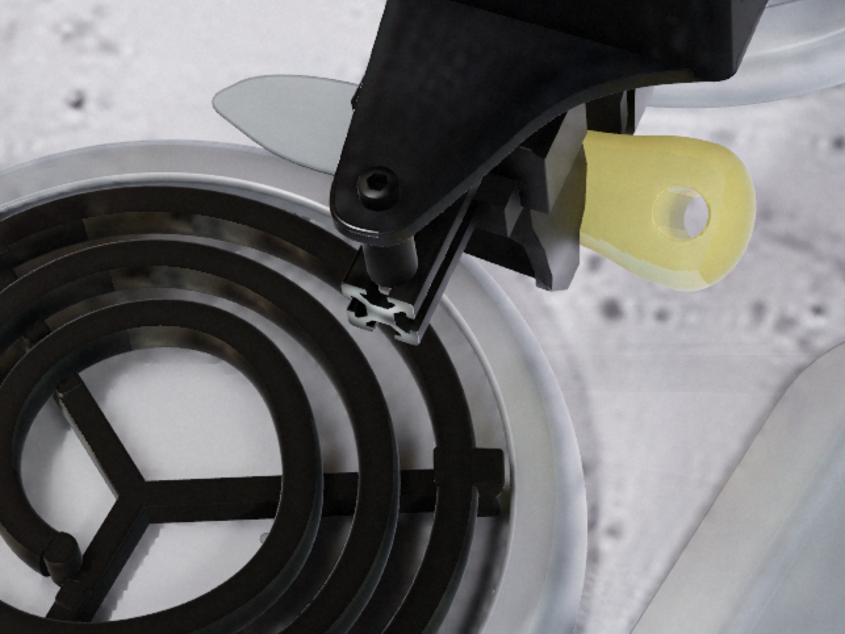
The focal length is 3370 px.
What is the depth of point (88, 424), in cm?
51.8
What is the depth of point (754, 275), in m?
0.54
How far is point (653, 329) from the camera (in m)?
0.54
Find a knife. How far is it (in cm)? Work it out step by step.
Position in the image: (661, 183)
Opposite edges: (662, 286), (671, 135)
Span in pixels = √((671 − 662)² + (286 − 135)²) = 151 px
True span ≈ 2.2 cm
Distance from the camera = focal length × true span / span in pixels = 3370 × 2.2 / 151 = 49.1 cm
